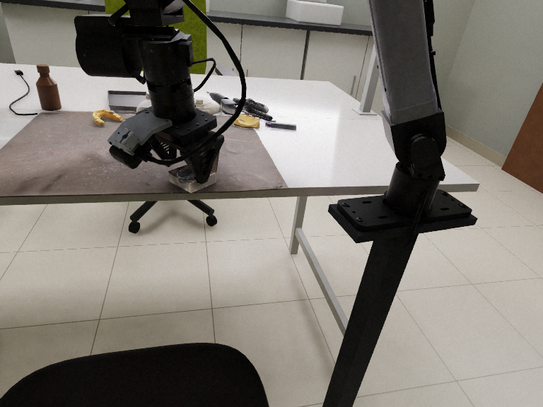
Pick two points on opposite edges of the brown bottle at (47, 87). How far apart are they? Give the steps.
Physical size ~ 9.6 cm
Edge pixels: (42, 64), (52, 110)
Size in the image = sqrt((52 - 42)**2 + (110 - 64)**2) = 47 px
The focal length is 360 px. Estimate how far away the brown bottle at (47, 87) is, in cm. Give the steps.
Distance = focal length * physical size / size in the image = 360 * 9.6 / 47 = 73.5 cm
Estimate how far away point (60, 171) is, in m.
0.561
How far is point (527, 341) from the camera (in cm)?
136.7
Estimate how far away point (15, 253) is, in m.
1.499
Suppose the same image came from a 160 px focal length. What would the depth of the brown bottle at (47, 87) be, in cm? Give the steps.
Distance = focal length * physical size / size in the image = 160 * 9.6 / 47 = 32.7 cm
